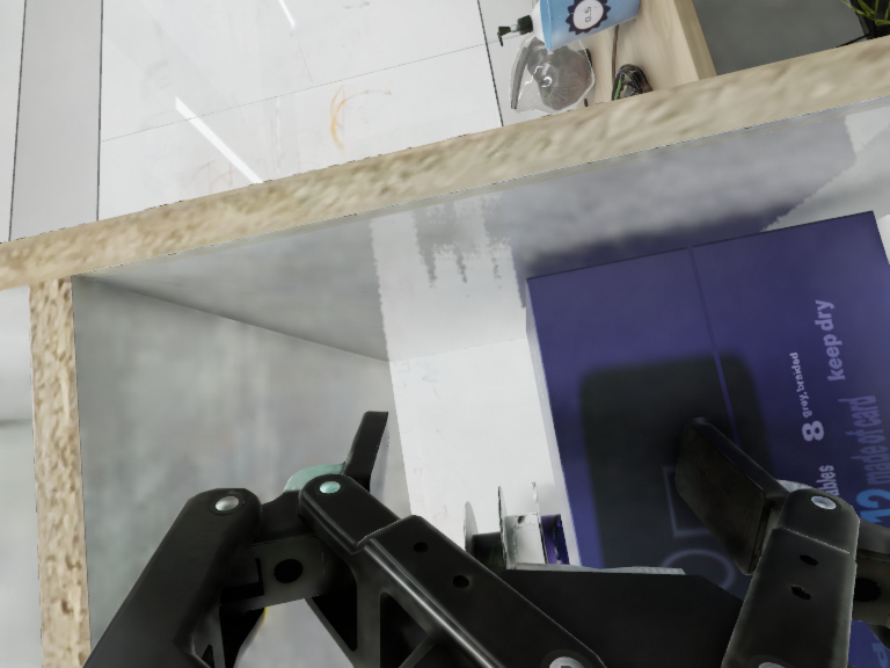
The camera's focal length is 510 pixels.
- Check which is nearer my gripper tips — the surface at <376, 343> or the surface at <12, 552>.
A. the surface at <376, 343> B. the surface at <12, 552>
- A
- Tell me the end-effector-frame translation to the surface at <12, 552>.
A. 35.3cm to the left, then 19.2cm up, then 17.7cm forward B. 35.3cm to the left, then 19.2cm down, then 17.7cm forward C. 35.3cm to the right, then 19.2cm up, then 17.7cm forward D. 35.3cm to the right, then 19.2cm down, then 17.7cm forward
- B
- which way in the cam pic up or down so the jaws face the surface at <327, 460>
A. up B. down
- B
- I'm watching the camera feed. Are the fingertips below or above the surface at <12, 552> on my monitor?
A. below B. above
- B
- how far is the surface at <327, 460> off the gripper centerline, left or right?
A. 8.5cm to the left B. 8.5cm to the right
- A
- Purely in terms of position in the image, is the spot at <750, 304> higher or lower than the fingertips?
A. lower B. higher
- B
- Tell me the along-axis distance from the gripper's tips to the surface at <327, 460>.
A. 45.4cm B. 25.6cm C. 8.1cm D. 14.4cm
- C
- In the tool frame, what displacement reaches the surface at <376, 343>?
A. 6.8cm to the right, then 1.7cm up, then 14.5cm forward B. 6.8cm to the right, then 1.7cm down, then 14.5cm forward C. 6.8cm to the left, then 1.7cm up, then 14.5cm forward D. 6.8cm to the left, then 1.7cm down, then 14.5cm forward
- D
